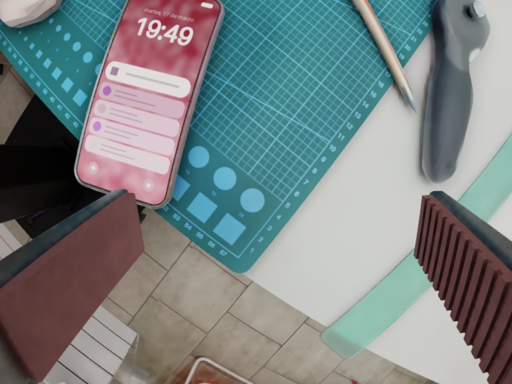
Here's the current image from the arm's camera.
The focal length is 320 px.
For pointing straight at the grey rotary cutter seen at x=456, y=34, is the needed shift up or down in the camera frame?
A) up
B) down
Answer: A) up
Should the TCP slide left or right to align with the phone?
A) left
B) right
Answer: A) left
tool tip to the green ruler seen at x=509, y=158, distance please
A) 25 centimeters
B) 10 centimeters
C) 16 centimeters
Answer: A) 25 centimeters
